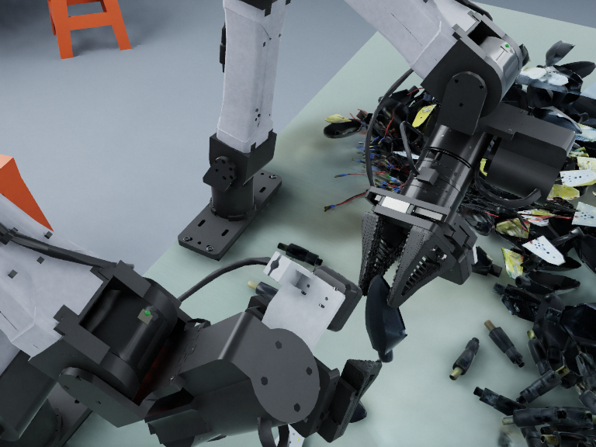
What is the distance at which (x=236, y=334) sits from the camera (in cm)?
31.7

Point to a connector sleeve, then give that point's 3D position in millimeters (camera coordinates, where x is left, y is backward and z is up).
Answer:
(512, 355), at (-262, -658, -160)

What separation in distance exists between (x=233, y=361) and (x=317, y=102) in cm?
85.0

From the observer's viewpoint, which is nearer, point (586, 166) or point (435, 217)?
point (435, 217)

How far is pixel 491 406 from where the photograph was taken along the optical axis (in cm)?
61.5

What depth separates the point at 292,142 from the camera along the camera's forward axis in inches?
38.68

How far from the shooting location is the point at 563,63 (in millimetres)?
1267

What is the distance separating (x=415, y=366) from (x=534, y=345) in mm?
151

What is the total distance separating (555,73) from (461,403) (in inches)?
21.40

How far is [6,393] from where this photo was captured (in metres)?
0.438

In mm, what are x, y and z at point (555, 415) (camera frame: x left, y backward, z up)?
(-271, -567, -202)

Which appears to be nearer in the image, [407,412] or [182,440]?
[182,440]

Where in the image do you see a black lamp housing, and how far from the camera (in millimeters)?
(511, 294), 721 millimeters

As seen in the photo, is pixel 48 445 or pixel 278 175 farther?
pixel 278 175

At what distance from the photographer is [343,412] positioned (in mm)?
432

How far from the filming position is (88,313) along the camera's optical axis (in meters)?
0.354

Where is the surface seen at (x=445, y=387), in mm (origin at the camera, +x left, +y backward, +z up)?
(-174, -636, -193)

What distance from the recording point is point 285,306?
1.413ft

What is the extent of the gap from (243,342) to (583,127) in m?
0.771
